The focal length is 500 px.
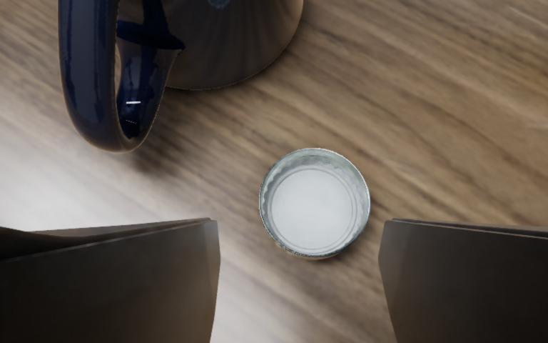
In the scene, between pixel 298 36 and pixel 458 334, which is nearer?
pixel 458 334

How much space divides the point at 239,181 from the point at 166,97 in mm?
44

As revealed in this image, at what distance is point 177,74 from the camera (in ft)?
0.60

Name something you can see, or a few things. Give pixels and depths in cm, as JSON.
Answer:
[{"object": "bottle cap", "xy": [323, 197], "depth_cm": 18.3}]

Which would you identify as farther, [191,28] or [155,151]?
[155,151]

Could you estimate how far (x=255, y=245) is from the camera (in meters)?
0.18

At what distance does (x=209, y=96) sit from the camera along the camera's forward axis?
0.20 meters

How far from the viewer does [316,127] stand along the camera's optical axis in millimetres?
192

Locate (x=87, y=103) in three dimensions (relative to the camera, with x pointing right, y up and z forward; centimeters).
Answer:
(-5.0, 1.8, 13.4)

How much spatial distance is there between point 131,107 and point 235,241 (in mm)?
59

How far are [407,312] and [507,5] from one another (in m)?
0.17

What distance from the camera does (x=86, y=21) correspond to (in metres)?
0.12

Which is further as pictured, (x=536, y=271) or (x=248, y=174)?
(x=248, y=174)

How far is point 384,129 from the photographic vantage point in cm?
19.2

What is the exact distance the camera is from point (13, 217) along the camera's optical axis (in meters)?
0.18

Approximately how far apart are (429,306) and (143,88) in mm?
126

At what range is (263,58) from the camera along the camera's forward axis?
0.617 ft

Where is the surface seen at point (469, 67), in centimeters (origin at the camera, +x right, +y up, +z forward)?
(7.8, 4.1, 19.9)
